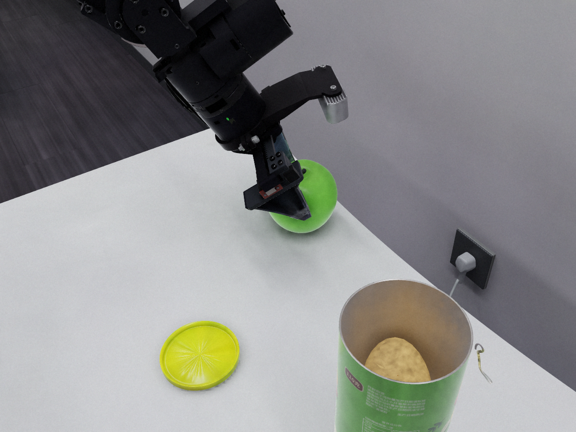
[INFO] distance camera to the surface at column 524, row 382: 19.7 inches
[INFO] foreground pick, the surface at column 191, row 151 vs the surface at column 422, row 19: The surface at column 191, row 151
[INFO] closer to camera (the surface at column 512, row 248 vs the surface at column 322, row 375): The surface at column 322, row 375
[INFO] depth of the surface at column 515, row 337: 40.5 inches
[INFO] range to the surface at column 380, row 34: 41.0 inches
